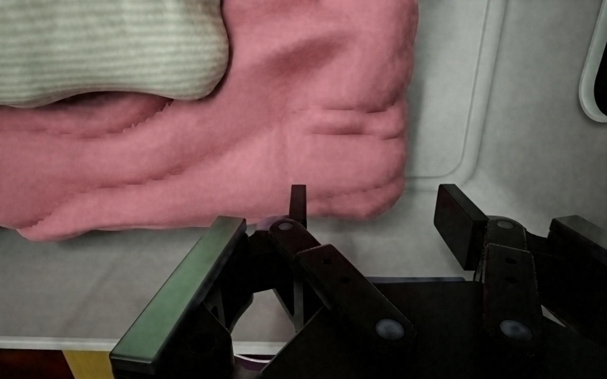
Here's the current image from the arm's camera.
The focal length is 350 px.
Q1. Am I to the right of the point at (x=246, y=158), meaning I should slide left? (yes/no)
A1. Yes.

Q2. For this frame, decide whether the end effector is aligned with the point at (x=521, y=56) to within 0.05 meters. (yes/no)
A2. No.

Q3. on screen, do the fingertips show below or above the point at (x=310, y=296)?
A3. In the picture, the fingertips are above the point at (x=310, y=296).

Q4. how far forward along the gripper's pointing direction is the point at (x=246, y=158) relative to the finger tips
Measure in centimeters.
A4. That'd be 2.8 centimeters.

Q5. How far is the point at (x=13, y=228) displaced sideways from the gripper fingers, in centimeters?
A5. About 20.0 centimeters left, I think.

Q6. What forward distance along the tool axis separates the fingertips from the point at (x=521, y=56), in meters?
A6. Around 0.080 meters forward.

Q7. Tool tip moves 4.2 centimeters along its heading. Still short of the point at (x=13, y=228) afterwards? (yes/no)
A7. No.

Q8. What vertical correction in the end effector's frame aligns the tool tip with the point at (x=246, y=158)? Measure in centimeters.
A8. Shift 1.1 centimeters up.

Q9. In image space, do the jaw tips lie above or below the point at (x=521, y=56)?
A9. In the camera image, the jaw tips are below the point at (x=521, y=56).

